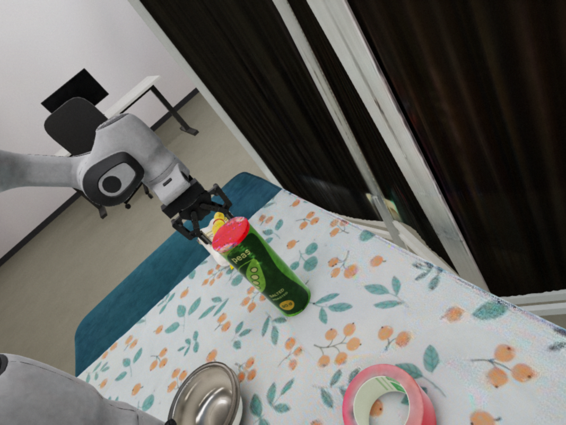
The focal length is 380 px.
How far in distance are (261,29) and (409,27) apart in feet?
2.022

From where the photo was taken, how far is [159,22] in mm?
1293

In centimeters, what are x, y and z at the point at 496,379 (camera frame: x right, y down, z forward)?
(24.4, 19.0, 42.7)

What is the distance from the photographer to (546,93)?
58.0cm

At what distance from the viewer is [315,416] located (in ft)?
1.695

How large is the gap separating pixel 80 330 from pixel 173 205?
59.8 cm

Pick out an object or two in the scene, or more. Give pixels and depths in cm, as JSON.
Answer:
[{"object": "red tape roll", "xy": [421, 410], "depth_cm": 40.7}]

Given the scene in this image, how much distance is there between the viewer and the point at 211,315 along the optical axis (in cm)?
79.1

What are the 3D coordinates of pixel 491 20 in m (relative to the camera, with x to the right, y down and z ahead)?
(0.293, -0.269, 0.524)

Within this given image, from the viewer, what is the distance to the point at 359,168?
1.256m

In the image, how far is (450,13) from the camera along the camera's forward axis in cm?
52.4

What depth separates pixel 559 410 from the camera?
1.240 feet

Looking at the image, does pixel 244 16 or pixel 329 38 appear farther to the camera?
pixel 244 16

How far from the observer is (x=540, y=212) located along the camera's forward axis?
75.3cm

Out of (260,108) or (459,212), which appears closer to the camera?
(459,212)

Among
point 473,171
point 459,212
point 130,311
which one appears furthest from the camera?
point 130,311

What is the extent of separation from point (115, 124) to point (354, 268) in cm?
50.7

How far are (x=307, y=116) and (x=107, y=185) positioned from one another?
0.704 m
